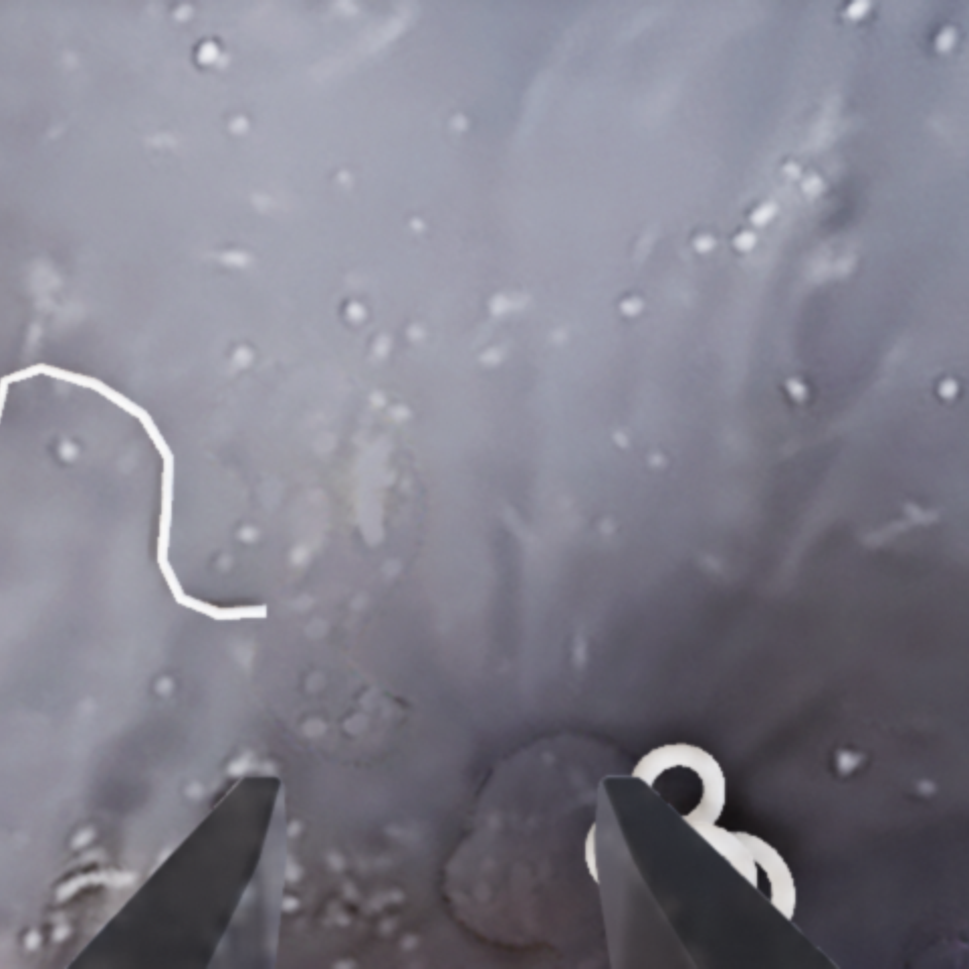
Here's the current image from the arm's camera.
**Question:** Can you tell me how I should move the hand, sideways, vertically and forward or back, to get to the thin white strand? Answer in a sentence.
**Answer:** Head 4.4cm to the left, 1.2cm up and 6.6cm forward.

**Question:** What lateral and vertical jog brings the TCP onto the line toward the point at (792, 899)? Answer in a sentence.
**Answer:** Move 6.1cm to the right and 5.5cm down to align with the point at (792, 899).

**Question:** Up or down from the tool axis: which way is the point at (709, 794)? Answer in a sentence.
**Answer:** In gripper coordinates, pointing straight at the point at (709, 794) requires the gripper to move down.

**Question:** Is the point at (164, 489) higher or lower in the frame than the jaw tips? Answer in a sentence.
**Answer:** In the frame, the point at (164, 489) appears higher than the jaw tips.

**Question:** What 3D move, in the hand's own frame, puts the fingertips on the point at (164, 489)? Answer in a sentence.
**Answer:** The hand-frame displacement from the fingertips to the point at (164, 489) is 4.5cm to the left, 1.0cm up and 6.6cm forward.

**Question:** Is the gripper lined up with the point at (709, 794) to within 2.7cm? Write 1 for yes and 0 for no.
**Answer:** 0

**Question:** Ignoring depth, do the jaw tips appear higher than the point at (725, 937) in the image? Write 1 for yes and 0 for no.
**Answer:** 1.

